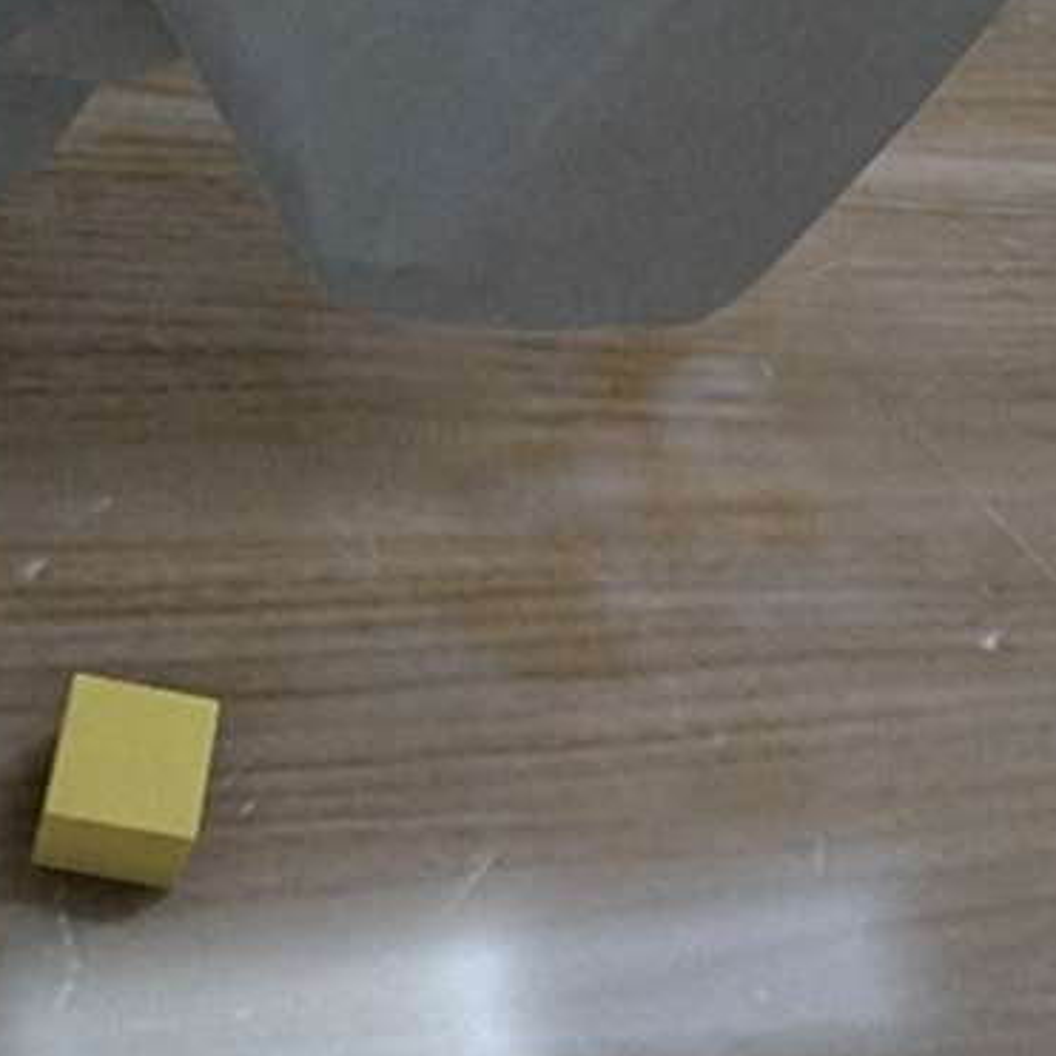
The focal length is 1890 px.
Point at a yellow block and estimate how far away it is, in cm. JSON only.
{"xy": [132, 750], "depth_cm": 30.8}
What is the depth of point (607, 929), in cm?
33.8
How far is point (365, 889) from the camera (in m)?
0.331
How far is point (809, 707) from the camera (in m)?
0.374
